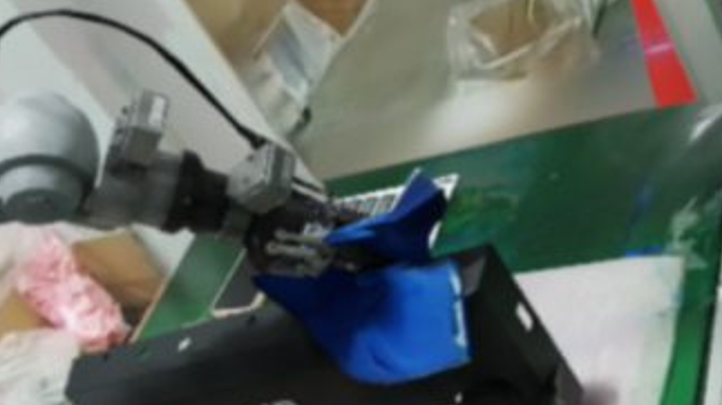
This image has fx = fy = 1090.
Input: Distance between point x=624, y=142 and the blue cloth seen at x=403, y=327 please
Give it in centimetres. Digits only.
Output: 50.4
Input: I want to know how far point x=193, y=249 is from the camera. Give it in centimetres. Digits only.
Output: 161.9
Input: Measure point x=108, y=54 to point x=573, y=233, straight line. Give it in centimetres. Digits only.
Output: 74.3
